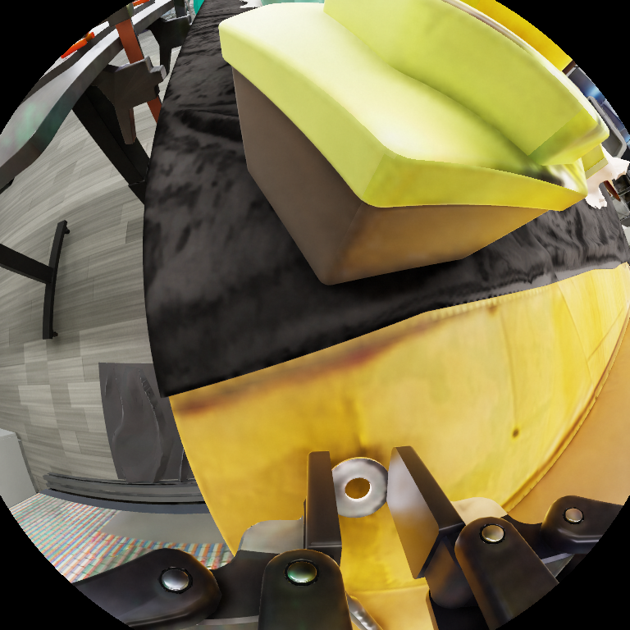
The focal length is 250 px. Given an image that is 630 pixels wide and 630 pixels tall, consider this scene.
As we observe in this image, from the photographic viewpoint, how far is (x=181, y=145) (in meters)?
0.085

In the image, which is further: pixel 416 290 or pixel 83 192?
pixel 83 192

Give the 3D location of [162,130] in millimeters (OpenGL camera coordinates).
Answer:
(-78, 94, -85)

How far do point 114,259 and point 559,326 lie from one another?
1.382m

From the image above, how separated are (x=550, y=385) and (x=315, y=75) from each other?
164 millimetres

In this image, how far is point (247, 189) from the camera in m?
0.085

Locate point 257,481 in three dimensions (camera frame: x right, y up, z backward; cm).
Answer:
(-2.0, -5.7, -7.2)

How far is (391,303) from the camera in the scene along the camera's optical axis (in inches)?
3.32

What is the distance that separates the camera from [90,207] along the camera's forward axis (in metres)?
0.910

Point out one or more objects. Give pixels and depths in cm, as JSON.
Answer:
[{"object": "emergency stop button", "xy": [404, 139], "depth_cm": 2.1}, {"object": "washer", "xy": [347, 469], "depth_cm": 6.9}]

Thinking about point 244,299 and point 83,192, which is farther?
point 83,192

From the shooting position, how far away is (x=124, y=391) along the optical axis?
2.623 ft

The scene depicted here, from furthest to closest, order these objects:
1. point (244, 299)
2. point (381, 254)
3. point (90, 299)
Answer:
point (90, 299)
point (244, 299)
point (381, 254)

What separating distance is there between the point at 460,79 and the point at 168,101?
0.155m

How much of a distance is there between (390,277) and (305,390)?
0.049 m

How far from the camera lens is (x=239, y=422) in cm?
7.4

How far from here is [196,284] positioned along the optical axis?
0.078 metres

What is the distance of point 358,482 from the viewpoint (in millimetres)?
75
